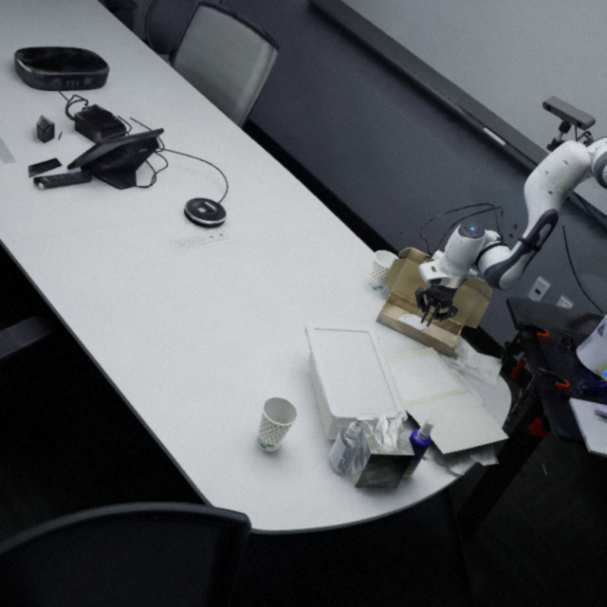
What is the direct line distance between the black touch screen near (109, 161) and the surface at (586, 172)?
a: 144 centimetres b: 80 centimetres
a
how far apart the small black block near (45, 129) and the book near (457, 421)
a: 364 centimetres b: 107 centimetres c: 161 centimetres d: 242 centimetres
c
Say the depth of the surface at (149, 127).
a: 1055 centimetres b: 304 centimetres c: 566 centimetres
b
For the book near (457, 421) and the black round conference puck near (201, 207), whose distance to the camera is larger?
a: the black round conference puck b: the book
a
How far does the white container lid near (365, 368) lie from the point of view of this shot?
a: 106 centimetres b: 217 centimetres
b
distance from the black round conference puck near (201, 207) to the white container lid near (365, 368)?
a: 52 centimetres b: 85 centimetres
b
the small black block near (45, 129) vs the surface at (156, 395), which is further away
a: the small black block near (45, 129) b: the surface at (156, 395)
a
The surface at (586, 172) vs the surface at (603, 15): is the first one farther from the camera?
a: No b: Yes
a
